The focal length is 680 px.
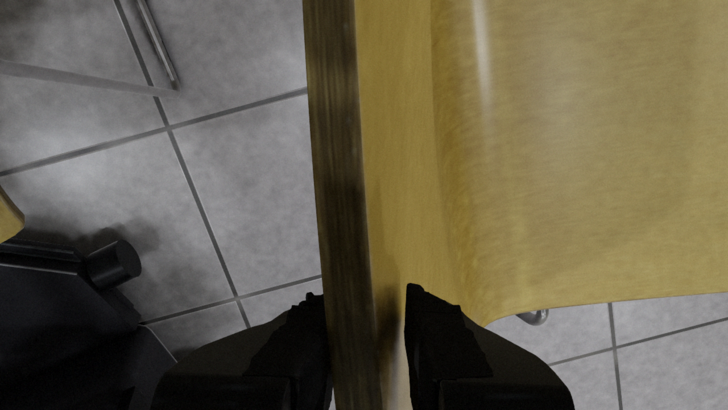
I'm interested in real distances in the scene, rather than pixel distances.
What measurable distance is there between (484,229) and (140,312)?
2.309ft

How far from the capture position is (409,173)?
0.220 metres

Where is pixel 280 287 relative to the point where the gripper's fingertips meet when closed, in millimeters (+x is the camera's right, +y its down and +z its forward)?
(-137, 110, 915)

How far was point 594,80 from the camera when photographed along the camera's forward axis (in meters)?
0.523

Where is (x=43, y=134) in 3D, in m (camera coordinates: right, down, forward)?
(-0.449, -0.098, 0.946)

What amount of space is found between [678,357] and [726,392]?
144 mm

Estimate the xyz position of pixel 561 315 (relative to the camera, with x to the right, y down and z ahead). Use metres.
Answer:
(0.340, 0.189, 1.162)

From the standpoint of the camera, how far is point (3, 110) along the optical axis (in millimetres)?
926

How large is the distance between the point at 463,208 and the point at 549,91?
11.4 cm

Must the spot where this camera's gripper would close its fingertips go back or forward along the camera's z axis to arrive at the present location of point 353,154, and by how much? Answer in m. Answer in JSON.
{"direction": "back", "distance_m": 0.056}

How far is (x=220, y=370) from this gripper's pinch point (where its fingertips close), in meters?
0.080

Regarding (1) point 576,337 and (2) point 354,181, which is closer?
(2) point 354,181

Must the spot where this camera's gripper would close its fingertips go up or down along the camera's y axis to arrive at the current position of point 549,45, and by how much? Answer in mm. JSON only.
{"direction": "up", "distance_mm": 144}

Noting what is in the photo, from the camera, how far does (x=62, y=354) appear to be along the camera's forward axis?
1.014 m

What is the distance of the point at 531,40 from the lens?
1.675 feet

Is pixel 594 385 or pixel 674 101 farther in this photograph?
pixel 594 385

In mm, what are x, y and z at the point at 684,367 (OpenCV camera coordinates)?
(588, 297, 1238)

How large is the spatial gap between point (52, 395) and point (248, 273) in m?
0.325

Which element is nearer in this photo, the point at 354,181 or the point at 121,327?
the point at 354,181

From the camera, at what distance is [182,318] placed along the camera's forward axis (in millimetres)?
1095

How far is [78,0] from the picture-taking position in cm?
87.5

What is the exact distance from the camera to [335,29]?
0.115 m

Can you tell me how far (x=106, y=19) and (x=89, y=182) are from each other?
0.240m

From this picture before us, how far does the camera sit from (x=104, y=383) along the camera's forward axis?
914mm

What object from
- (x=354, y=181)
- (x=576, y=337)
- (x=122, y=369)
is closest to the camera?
(x=354, y=181)

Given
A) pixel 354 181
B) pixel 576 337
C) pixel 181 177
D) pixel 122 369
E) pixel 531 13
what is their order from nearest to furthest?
pixel 354 181 → pixel 531 13 → pixel 122 369 → pixel 181 177 → pixel 576 337

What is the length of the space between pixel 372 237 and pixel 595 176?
1.549 feet
